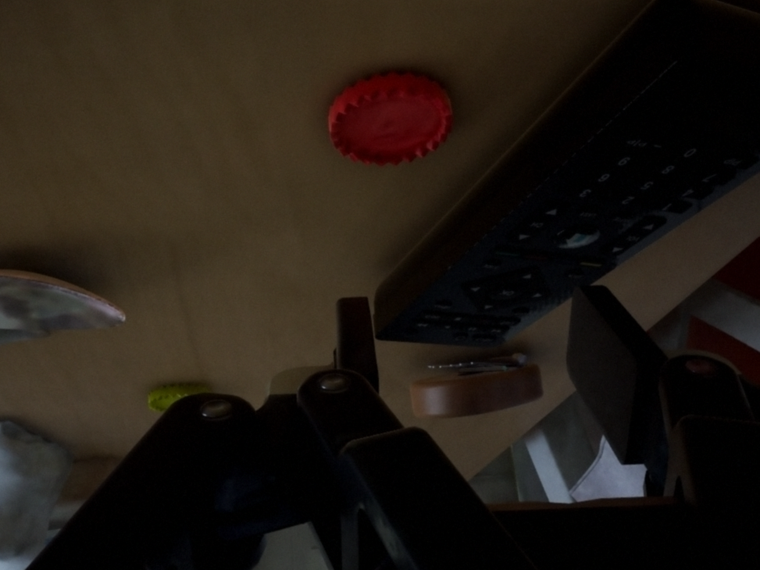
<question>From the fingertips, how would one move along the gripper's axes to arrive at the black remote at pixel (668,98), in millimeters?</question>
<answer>44 to the right / 47 up / 14 forward</answer>
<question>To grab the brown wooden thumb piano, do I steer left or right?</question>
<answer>right</answer>
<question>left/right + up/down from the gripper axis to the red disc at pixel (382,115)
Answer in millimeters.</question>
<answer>16 to the left / 38 up</answer>
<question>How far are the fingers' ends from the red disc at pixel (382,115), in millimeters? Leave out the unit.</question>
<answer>62</answer>
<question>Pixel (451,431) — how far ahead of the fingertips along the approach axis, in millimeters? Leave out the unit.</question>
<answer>296</answer>
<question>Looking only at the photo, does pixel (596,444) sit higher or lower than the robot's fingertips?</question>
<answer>Lower</answer>
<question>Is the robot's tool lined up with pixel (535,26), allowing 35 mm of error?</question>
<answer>No</answer>
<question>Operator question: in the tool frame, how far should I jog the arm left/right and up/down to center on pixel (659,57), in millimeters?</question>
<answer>39 to the right / 56 up</answer>
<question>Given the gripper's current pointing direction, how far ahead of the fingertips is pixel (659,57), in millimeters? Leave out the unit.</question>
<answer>11</answer>
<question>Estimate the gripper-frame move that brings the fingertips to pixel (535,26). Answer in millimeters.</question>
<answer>19 to the right / 60 up / 35 forward</answer>
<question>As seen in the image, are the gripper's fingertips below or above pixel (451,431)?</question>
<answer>Above</answer>
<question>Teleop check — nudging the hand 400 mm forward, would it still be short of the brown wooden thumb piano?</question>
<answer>No</answer>
